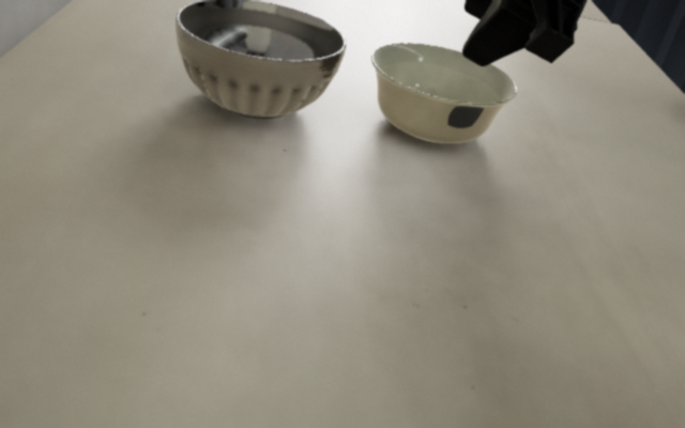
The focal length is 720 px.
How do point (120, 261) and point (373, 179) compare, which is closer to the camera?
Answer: Point (120, 261).
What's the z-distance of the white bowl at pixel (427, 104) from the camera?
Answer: Around 0.574 m.
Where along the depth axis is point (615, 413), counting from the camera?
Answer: Around 0.381 m.
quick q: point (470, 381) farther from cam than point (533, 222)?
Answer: Nope.
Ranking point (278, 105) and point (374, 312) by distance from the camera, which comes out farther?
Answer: Point (278, 105).
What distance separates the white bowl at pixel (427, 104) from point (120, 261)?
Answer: Around 0.278 m.
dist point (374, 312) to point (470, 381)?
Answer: Around 0.067 m.
